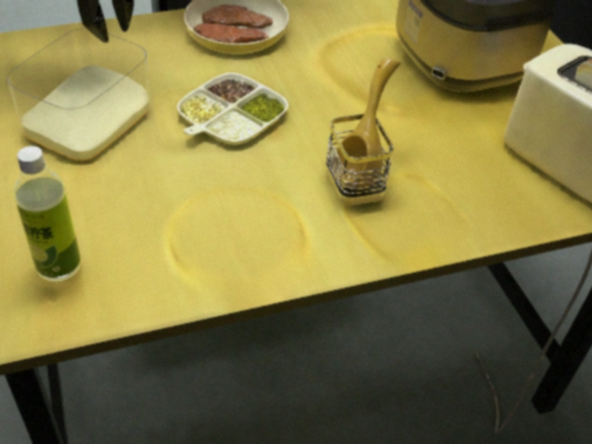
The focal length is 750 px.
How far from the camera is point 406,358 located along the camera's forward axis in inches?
72.37

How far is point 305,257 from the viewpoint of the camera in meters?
1.113

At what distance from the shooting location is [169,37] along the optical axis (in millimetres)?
1498

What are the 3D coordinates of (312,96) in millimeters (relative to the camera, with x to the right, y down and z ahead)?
(30, -230, 1386)

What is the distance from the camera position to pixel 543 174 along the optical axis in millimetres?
1270

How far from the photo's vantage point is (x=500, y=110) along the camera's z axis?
1387 mm

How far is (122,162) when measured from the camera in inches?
48.62

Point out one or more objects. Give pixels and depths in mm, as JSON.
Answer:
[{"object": "white divided dish", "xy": [202, 89], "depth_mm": 1352}, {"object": "green tea bottle", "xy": [41, 213], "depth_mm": 948}, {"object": "brown wooden spoon", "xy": [364, 147], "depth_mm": 1201}, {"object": "clear container", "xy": [120, 56], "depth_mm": 1306}]

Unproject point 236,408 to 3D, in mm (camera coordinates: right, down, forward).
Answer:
(-137, 427, 1714)

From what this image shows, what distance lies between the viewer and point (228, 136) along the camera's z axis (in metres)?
1.275

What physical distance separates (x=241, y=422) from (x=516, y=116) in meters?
0.903

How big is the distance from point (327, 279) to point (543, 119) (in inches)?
17.38

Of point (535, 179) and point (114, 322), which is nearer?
point (114, 322)

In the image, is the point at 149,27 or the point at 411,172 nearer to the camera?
the point at 411,172

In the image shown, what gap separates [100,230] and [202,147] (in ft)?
0.797

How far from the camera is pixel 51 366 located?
155.3cm

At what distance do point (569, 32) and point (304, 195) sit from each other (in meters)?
1.308

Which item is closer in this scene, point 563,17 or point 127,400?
point 127,400
